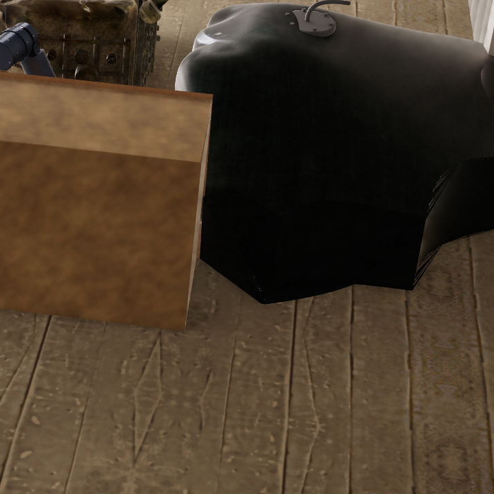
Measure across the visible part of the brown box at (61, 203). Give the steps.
True size ≈ 44.3 cm
Edges: (49, 314), (74, 85)
Size in pixels = √((74 − 49)² + (314 − 85)²) = 230 px
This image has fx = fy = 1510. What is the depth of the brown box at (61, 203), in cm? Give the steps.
Depth = focal length × true size / size in pixels = 1510 × 44.3 / 230 = 290.8 cm
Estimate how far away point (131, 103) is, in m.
2.859
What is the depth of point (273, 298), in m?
2.993
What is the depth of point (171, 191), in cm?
272.1
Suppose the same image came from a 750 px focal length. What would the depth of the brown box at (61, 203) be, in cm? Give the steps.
Depth = focal length × true size / size in pixels = 750 × 44.3 / 230 = 144.5 cm
